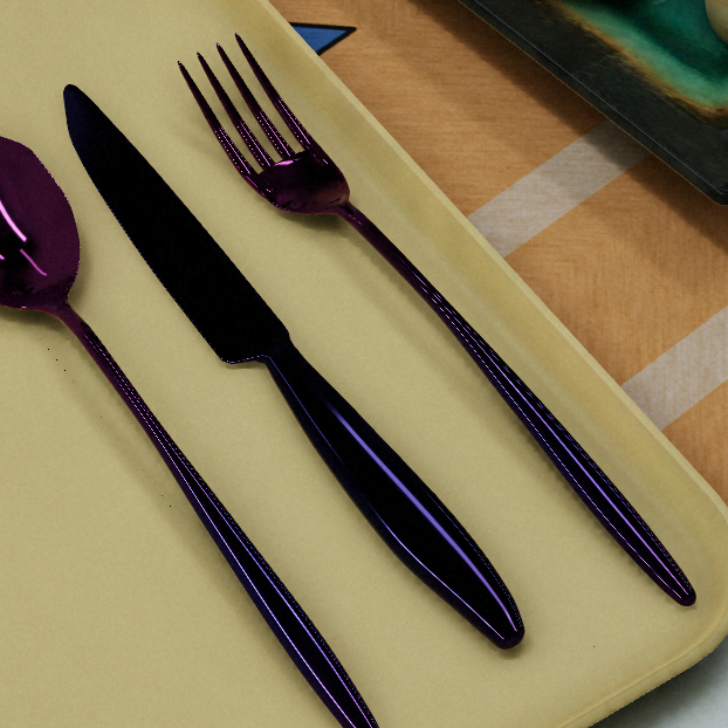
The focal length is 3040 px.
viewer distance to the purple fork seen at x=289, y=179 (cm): 81.8
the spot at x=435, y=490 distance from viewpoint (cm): 75.9
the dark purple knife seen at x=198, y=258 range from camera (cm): 80.0
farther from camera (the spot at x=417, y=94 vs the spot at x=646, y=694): spot at x=417, y=94
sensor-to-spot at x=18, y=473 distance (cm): 75.9
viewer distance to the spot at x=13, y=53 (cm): 84.8
